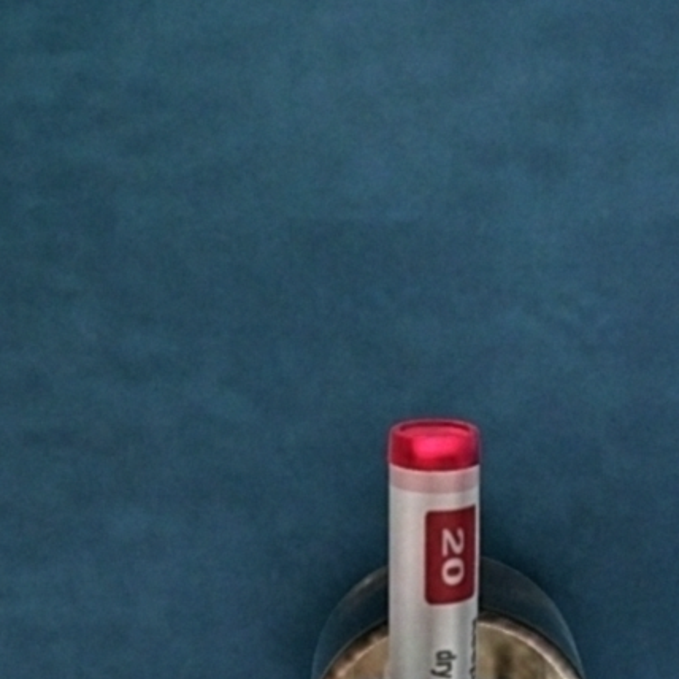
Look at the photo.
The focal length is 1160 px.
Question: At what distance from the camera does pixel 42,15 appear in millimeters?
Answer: 248 mm

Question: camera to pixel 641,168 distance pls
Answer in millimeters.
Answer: 248 mm

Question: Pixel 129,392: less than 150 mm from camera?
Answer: nope

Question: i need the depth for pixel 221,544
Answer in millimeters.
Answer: 267 mm

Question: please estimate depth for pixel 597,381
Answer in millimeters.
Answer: 256 mm

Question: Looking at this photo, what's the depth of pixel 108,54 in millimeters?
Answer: 249 mm

